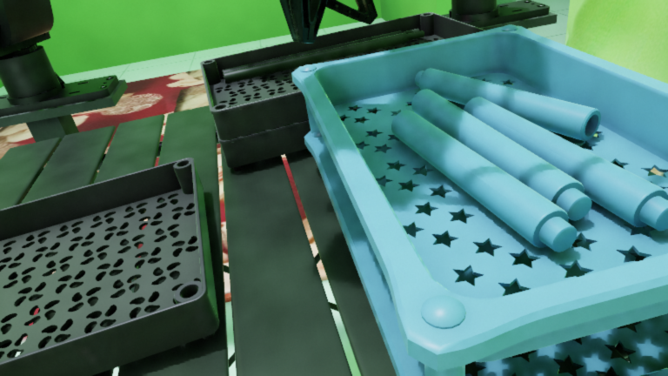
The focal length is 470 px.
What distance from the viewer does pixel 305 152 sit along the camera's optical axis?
1.404 feet

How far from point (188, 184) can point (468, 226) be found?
23.2cm

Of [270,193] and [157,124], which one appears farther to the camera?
[157,124]

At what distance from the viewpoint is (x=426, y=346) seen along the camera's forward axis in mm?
130

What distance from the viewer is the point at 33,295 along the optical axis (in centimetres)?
29.8

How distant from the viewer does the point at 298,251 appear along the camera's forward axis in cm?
30.8

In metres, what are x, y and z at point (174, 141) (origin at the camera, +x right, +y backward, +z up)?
(-0.166, -0.492, 0.048)

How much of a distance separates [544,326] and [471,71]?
0.935ft

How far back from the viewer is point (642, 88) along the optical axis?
0.251 metres

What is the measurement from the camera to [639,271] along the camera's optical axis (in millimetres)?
141

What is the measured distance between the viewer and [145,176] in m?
0.371

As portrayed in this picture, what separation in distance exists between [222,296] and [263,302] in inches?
1.09

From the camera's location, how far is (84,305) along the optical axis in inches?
11.06

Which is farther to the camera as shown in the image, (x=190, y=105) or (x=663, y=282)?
(x=190, y=105)

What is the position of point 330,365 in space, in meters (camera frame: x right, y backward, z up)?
(-0.002, -0.229, -0.086)

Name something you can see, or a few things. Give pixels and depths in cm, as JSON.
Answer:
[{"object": "black tray", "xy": [131, 335], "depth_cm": 23.3}, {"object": "blue rod", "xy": [449, 154], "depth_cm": 24.4}]

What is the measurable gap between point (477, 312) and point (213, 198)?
28.4 cm

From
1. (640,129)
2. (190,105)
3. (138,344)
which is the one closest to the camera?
(138,344)
